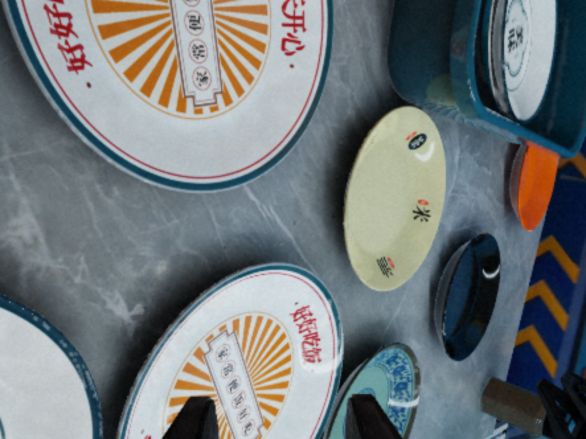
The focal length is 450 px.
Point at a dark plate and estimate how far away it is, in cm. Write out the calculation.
Location: (460, 300)
Opposite edges: (451, 358), (482, 232)
Size in pixels = sqrt((482 - 451)^2 + (358 - 232)^2) = 130 px
True size ≈ 14.2 cm
Distance = focal length * true size / size in pixels = 450 * 14.2 / 130 = 49.2 cm
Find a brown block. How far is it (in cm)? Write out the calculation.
Location: (515, 411)
Opposite edges: (506, 422), (522, 388)
Size in pixels = sqrt((522 - 506)^2 + (422 - 388)^2) = 38 px
True size ≈ 5.3 cm
Distance = focal length * true size / size in pixels = 450 * 5.3 / 38 = 62.8 cm
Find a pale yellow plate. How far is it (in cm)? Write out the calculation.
Location: (384, 229)
Opposite edges: (379, 290), (409, 105)
Size in pixels = sqrt((409 - 379)^2 + (290 - 105)^2) = 187 px
True size ≈ 14.6 cm
Distance = focal length * true size / size in pixels = 450 * 14.6 / 187 = 35.1 cm
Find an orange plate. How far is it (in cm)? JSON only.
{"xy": [527, 193], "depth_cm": 62.9}
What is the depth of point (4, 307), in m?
0.17
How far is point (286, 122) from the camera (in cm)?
26.1
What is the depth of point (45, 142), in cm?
19.0
